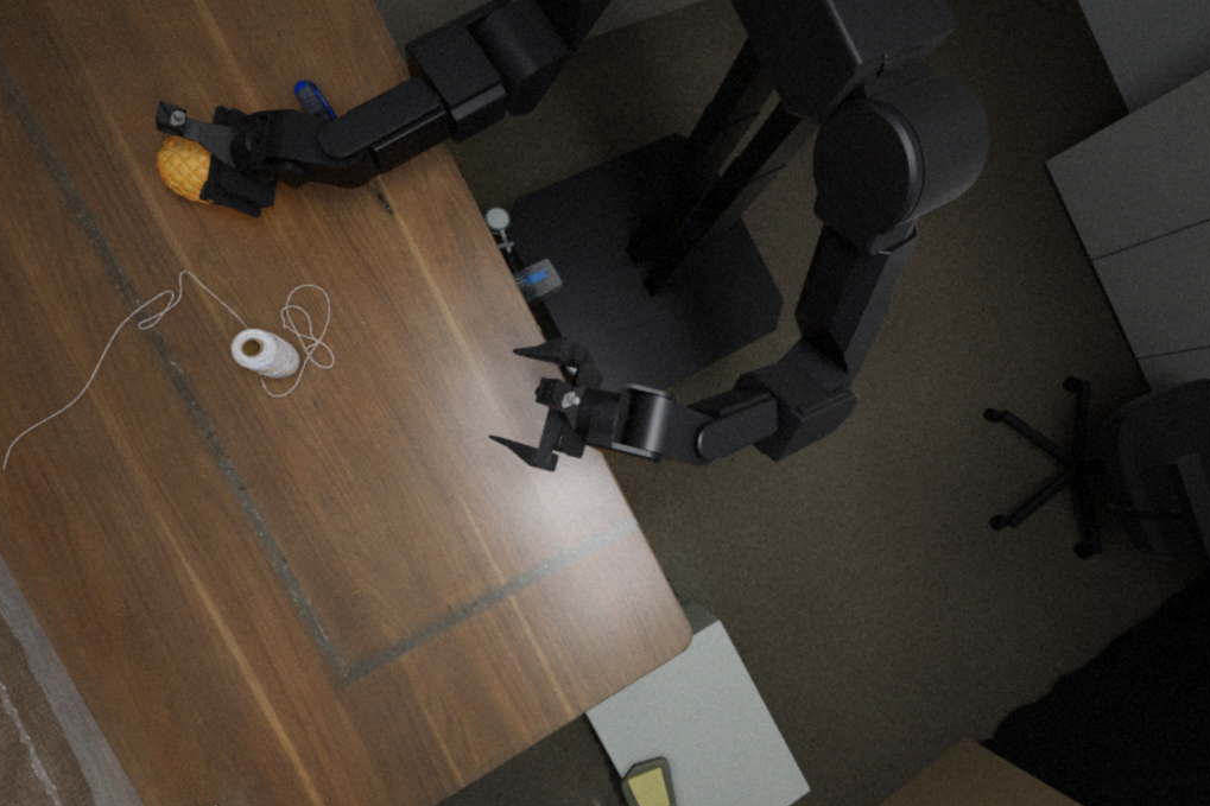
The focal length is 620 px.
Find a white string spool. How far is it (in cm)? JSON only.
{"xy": [264, 350], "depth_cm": 77.1}
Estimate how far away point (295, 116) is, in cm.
72.1
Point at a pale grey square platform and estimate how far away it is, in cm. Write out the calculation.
Pixel: (710, 789)
Endpoints: (621, 776), (763, 700)
Size in the image = sqrt((763 - 621)^2 + (776 - 700)^2) = 161 px
Physical size ≈ 41.0 cm
Distance = focal length * physical size / size in the image = 620 * 41.0 / 161 = 157.9 cm
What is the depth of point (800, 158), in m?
2.06
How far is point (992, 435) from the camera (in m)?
2.16
